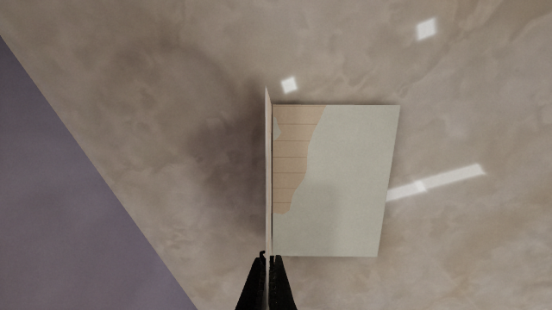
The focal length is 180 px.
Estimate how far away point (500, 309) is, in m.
0.20
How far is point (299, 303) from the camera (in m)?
0.20
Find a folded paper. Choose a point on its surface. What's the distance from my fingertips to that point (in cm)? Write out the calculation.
Where the fingertips would meet: pixel (269, 266), depth ≈ 9.1 cm
Folded paper: pixel (331, 180), depth ≈ 14.4 cm
Forward = object depth - fingertip depth = 14.4 - 9.1 = 5.3 cm
Right of the fingertips ≈ 4.8 cm
Down from the fingertips ≈ -3.6 cm
Distance = √(forward² + right² + down²) = √(5.3² + 4.8² + (-3.6)²) = 8.0 cm
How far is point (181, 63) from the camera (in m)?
0.13
